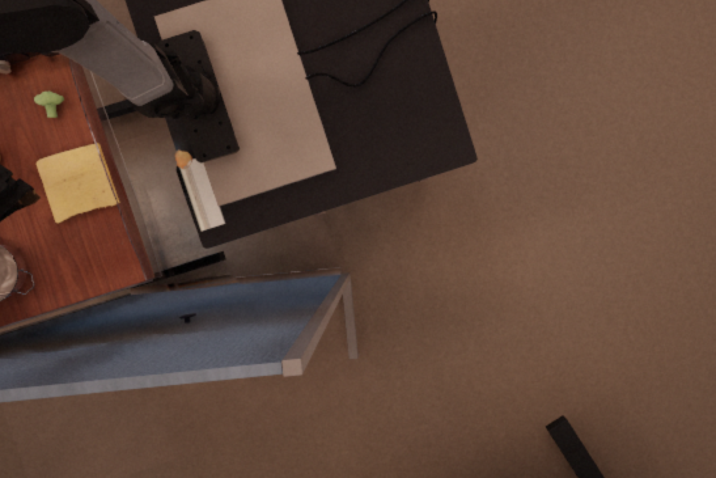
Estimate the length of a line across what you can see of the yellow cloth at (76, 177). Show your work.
Actual size ≈ 10.2 cm
Edges: (67, 150), (87, 211)
Apparent size = √((87 − 67)² + (211 − 150)²) = 64 px
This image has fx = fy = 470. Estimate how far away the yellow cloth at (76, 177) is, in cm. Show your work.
Depth = focal length × actual size / apparent size = 470 × 10.2 / 64 = 74.9 cm
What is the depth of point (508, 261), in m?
1.521
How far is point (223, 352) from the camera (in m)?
0.664
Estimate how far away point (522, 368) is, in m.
1.534
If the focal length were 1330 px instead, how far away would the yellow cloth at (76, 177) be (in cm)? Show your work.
Depth = focal length × actual size / apparent size = 1330 × 10.2 / 64 = 212.0 cm
